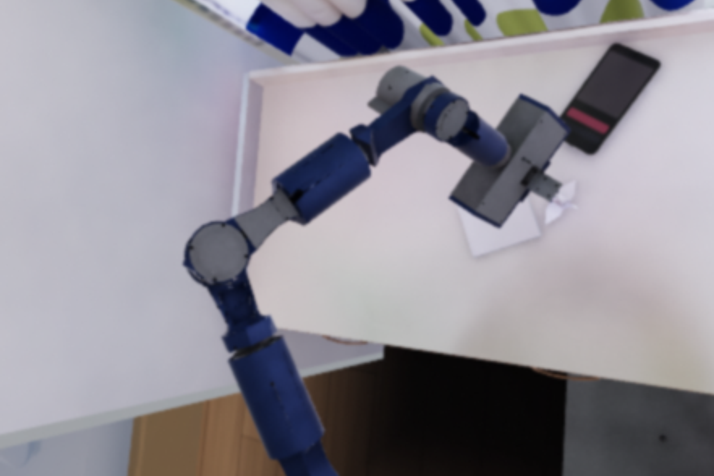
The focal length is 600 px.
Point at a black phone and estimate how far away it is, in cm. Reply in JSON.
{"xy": [619, 88], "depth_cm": 85.6}
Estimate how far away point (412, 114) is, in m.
0.645
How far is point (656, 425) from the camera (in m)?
1.133
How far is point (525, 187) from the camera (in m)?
0.771
